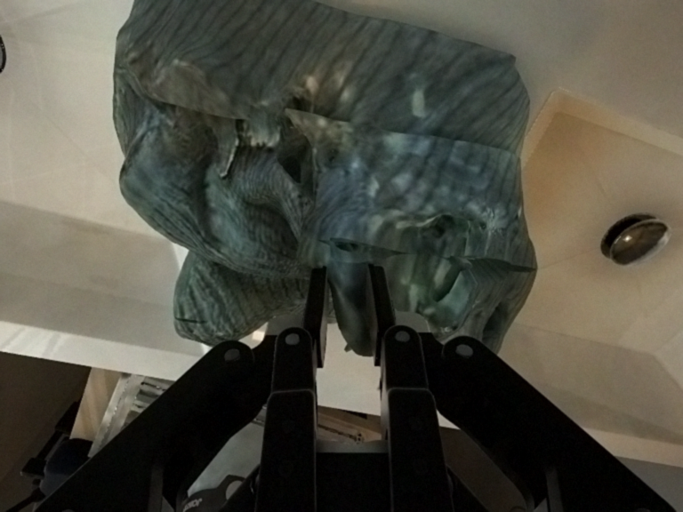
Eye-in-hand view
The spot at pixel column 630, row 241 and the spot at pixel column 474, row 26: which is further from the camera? the spot at pixel column 630, row 241
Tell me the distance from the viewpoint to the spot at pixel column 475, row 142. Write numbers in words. one hundred sixty-eight millimetres
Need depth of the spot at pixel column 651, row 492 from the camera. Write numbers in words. sixty-seven millimetres
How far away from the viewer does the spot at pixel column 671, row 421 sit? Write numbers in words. four hundred sixty millimetres
